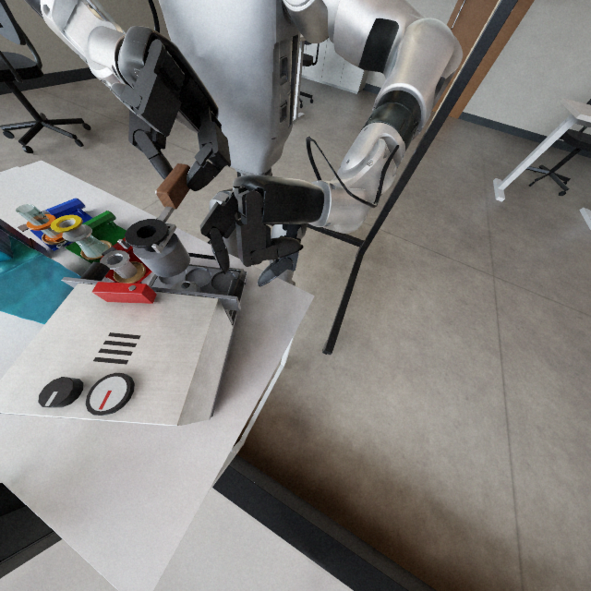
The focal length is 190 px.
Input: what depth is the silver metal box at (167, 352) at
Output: roughly 0.185 meters
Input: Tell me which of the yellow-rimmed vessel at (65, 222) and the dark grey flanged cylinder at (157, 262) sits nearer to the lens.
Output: the dark grey flanged cylinder
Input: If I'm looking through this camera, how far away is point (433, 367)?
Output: roughly 1.088 meters
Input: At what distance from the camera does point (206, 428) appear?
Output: roughly 0.251 meters
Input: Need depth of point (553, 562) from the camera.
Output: roughly 0.740 meters
